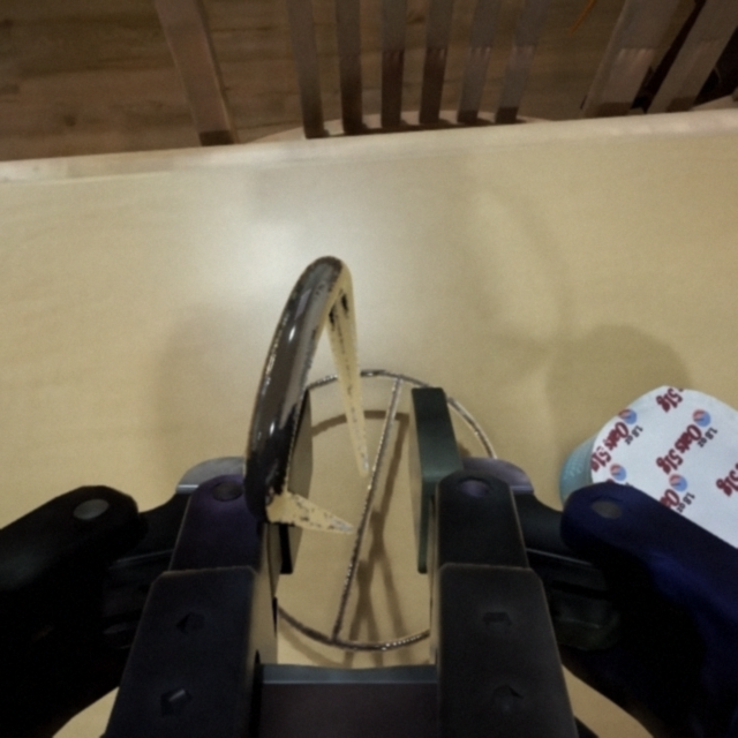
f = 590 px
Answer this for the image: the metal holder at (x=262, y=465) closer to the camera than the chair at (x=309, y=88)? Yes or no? yes
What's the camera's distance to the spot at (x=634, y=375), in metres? 0.396 m
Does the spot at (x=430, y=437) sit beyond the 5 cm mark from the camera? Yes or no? yes
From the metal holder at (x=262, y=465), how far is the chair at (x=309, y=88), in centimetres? 64.1 cm
